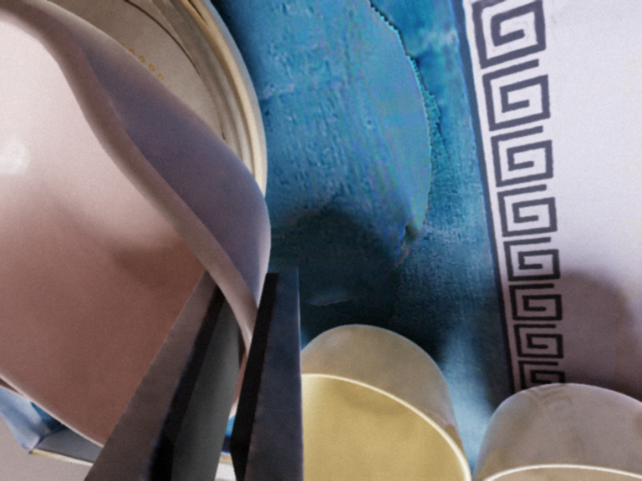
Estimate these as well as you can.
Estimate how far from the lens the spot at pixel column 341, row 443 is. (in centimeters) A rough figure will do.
25 centimeters.
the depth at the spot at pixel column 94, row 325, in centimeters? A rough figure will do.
18 centimeters.
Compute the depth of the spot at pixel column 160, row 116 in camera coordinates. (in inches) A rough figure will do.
4 inches.
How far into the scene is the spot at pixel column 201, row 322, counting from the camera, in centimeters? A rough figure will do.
7 centimeters.
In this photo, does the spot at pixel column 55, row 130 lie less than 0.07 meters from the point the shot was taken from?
No.
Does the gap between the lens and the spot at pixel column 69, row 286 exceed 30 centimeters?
No.
